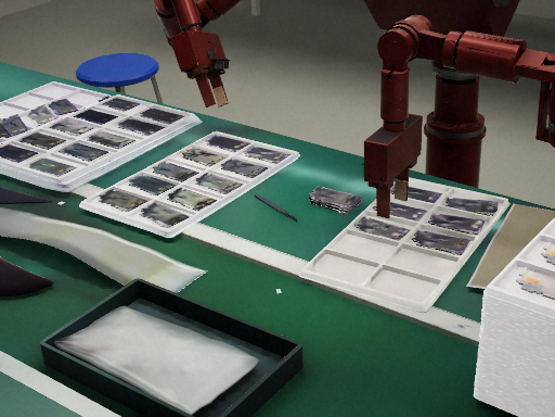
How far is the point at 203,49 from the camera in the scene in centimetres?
179.9

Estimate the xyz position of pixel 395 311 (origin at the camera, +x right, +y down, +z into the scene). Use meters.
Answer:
(0.181, 0.157, 1.337)

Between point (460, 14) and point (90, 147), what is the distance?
0.823 metres

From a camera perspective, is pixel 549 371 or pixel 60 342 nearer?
pixel 549 371

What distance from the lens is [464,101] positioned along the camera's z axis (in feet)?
6.504

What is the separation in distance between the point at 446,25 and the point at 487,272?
2.026 feet

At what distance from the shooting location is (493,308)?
42.37 inches

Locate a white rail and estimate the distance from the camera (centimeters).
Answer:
[434, 315], 132.1 centimeters

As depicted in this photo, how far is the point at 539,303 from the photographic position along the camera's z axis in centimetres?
103.6

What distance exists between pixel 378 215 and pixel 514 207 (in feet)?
0.906

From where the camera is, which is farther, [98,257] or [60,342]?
[98,257]

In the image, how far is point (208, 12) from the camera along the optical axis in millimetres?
2049

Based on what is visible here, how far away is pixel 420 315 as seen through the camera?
1323 mm

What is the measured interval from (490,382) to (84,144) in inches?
43.29

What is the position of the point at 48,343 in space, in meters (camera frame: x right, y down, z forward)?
(-0.332, 0.196, 1.262)

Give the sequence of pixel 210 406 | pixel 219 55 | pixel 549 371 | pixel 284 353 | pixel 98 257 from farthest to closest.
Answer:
pixel 219 55 > pixel 98 257 > pixel 284 353 > pixel 210 406 > pixel 549 371

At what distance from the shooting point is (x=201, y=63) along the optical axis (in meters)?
1.770

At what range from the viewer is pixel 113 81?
3.233 meters
